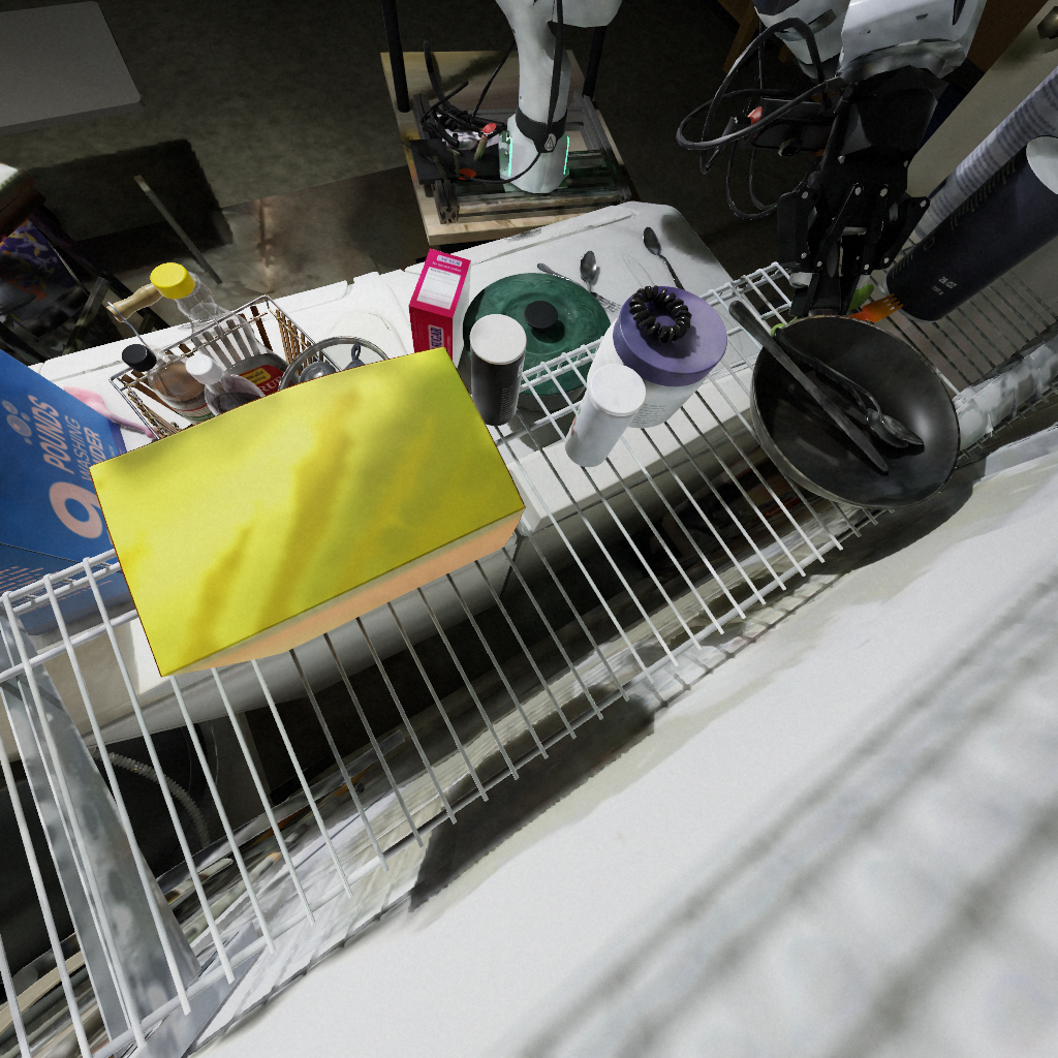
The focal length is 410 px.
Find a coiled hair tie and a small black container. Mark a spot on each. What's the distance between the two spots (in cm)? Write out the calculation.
Coiled hair tie: at (679, 316), depth ~ 31.3 cm
Small black container: at (498, 390), depth ~ 31.5 cm
Gap across the image ~ 15.0 cm
Depth gap = 31.5 - 31.3 = 0.2 cm
Total distance = sqrt(gap across the image**2 + depth gap**2) = sqrt(15.0**2 + 0.2**2) = 15.0 cm
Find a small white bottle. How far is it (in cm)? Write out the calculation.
Position in the image: (597, 434)
Edge pixels: (574, 419), (617, 441)
Span in the image = sqrt((617 - 574)**2 + (441 - 419)**2) = 48 px
Actual span ~ 4.0 cm
Depth = focal length * actual span / span in the image = 410 * 4.0 / 48 = 34.2 cm
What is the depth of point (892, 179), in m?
0.367
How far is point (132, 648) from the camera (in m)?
0.492
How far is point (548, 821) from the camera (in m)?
0.271
